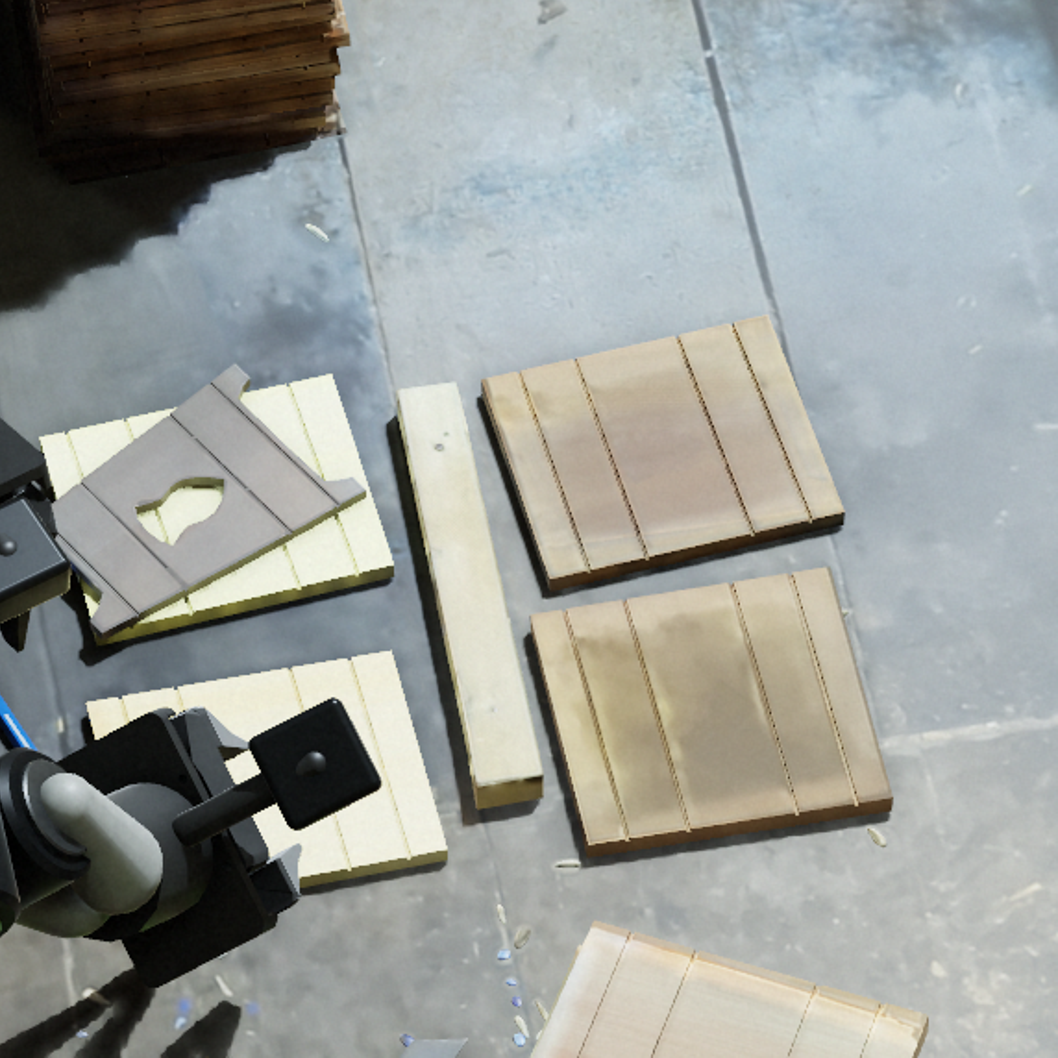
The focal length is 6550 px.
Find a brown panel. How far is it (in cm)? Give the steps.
Location: (613, 452)
Edge pixels: (514, 485), (807, 418)
Size in the image = sqrt((807 - 514)^2 + (485 - 418)^2) = 301 px
Real size: about 13.8 cm
Distance from the camera = focal length * real size / size in the image = 6550 * 13.8 / 301 = 300.3 cm
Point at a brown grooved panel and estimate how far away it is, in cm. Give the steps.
Location: (644, 683)
Edge pixels: (556, 737), (863, 688)
Size in the image = sqrt((863 - 556)^2 + (737 - 688)^2) = 311 px
Real size: about 13.7 cm
Distance from the camera = focal length * real size / size in the image = 6550 * 13.7 / 311 = 288.5 cm
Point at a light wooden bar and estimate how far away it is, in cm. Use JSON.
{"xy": [476, 655], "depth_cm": 289.5}
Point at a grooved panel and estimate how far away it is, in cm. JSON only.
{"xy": [258, 485], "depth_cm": 296.1}
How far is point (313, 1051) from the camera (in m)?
2.796
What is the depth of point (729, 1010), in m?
2.588
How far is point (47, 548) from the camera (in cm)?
273.9
